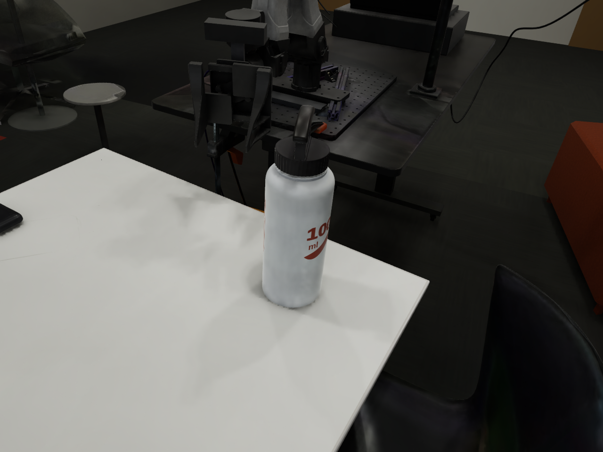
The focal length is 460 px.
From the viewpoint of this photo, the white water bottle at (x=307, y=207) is 0.57 m away.
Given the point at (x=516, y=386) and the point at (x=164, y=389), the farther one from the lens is the point at (x=516, y=386).
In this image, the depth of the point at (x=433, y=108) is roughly 1.12 m.
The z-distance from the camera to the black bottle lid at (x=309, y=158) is 0.55 m.
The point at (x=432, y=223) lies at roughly 2.15 m from the camera.
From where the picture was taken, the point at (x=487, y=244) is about 2.04 m away.
